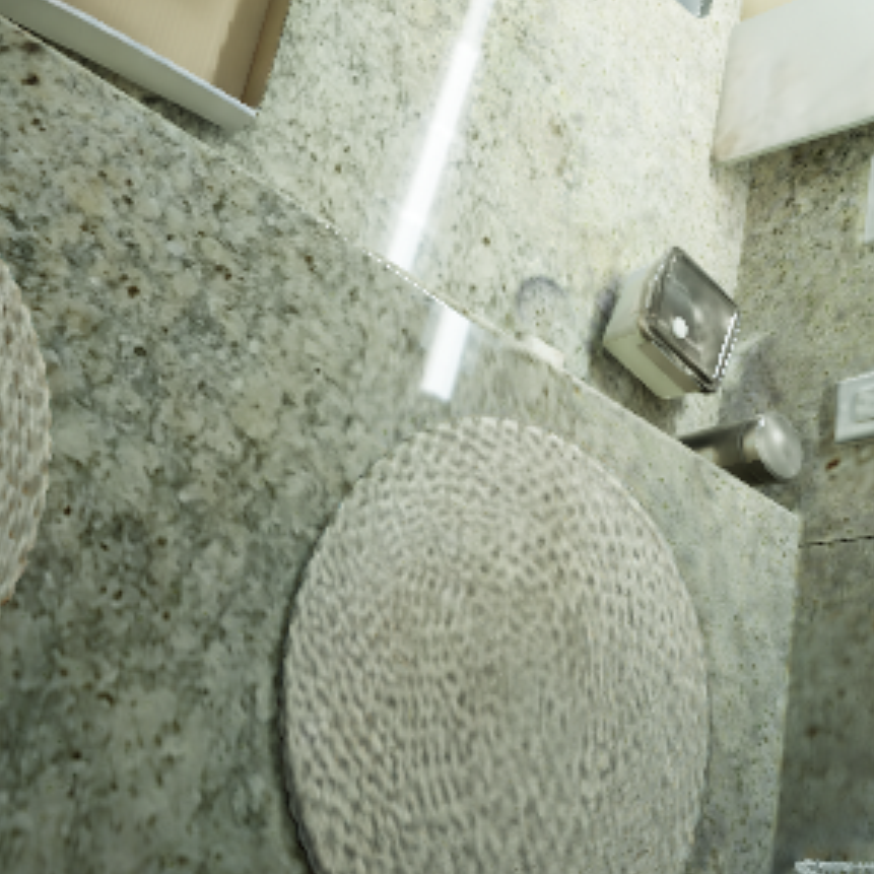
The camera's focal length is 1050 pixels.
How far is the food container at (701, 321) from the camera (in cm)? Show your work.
Real size ≈ 13.5 cm
Edge pixels: (627, 282), (723, 377)
Apparent size = √((723 - 627)² + (377 - 282)²) = 135 px
Distance = focal length · real size / apparent size = 1050 · 13.5 / 135 = 105.0 cm
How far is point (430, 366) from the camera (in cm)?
78.6
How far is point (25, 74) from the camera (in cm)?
66.5
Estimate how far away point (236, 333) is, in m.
0.701
